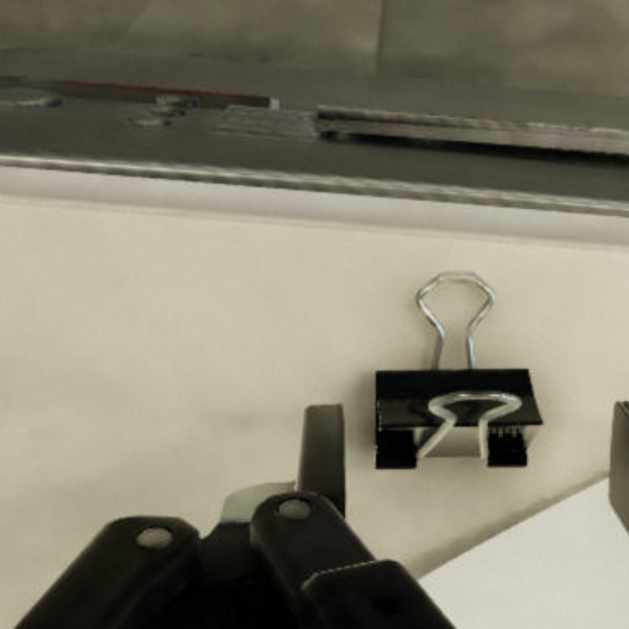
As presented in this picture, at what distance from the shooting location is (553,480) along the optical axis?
0.197 meters

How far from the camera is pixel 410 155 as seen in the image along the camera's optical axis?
0.242 meters

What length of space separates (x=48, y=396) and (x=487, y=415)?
92mm

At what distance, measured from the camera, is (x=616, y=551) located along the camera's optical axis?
0.200 metres

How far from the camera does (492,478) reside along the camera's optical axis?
19.7cm

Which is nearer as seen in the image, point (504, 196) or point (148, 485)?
point (148, 485)

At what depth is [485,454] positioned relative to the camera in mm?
185

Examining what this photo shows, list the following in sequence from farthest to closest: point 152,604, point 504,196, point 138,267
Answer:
point 504,196, point 138,267, point 152,604

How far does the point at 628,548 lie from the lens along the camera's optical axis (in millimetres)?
199

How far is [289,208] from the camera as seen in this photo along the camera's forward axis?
19.2 cm

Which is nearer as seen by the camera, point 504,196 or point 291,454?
point 291,454

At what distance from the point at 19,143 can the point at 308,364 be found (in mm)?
100

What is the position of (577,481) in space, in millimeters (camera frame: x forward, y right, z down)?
(197, 58, 37)

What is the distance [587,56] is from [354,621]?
1.005m

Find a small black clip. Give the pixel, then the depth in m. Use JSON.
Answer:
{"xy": [413, 398], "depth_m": 0.180}

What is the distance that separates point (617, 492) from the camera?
0.165 meters

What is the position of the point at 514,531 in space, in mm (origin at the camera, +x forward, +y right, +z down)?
(196, 44, 47)
